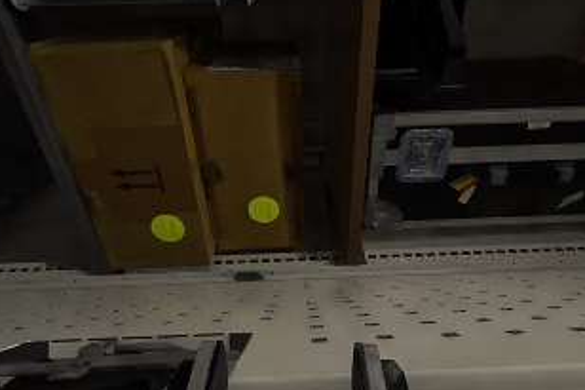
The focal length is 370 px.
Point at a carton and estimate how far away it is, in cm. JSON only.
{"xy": [249, 174], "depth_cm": 69.8}
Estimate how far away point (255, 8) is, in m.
1.032
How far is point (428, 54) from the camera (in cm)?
61.0
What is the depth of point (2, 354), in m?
0.267
